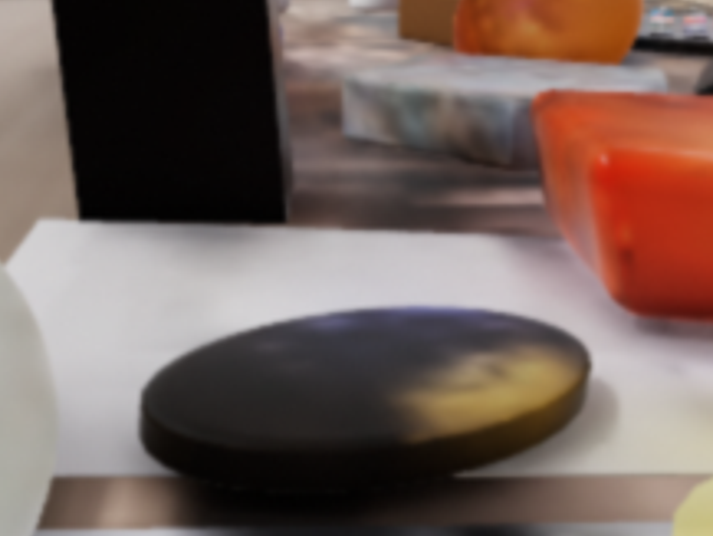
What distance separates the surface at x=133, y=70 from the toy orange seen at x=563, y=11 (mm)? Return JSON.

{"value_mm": 194}

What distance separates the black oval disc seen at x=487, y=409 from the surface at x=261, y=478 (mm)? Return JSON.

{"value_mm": 39}

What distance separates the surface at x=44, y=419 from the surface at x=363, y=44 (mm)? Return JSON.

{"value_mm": 530}

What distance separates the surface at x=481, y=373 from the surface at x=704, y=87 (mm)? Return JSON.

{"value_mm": 223}

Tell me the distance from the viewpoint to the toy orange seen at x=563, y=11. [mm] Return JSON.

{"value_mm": 436}

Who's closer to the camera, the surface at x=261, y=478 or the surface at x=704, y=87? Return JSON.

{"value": "surface at x=261, y=478"}

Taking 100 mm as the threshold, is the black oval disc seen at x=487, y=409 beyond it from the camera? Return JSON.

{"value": true}

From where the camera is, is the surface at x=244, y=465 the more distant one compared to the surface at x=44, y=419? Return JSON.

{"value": true}

